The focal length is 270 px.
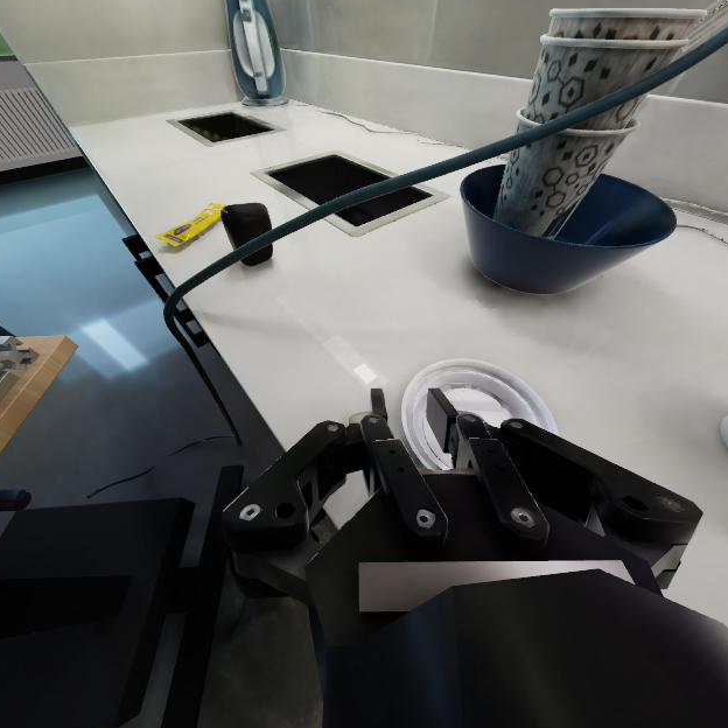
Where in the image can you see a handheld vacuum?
[244,9]

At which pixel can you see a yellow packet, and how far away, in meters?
[204, 219], 0.345 meters

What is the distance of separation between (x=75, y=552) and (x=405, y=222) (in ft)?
3.753

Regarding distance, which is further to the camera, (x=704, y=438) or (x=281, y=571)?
(x=704, y=438)

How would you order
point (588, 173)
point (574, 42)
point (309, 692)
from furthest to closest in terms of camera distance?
point (309, 692), point (588, 173), point (574, 42)

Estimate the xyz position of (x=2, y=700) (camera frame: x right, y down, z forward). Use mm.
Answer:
(-765, 712, 572)

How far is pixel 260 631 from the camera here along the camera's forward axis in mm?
768

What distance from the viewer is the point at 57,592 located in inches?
20.59

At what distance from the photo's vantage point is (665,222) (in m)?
0.226

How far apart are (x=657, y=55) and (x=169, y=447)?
1.429 metres

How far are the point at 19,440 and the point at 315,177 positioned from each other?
1.590m

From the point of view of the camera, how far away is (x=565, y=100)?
0.633ft

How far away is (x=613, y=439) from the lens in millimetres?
180

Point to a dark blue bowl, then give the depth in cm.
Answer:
[608, 229], 27.7 cm

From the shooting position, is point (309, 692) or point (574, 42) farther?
point (309, 692)

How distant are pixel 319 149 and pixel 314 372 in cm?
55.1

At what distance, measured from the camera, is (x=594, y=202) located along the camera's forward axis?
28.8 centimetres

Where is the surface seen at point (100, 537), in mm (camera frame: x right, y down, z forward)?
(-728, 478, 747)

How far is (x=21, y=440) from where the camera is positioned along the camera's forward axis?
110.2cm

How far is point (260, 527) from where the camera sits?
71mm
